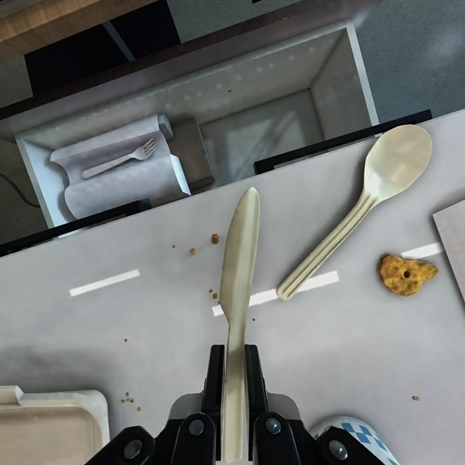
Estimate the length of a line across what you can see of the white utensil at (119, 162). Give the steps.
Actual size ≈ 16.8 cm
Opposite edges: (86, 178), (155, 145)
Size in the image = √((155 − 86)² + (178 − 145)²) = 76 px
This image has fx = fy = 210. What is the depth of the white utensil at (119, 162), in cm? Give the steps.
Depth = focal length × actual size ÷ size in the image = 210 × 16.8 ÷ 76 = 46.4 cm
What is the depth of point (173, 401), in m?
0.167
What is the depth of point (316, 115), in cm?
57.1
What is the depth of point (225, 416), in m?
0.115
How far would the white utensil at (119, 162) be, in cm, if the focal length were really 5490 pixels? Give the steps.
Depth = focal length × actual size ÷ size in the image = 5490 × 16.8 ÷ 76 = 1213.6 cm
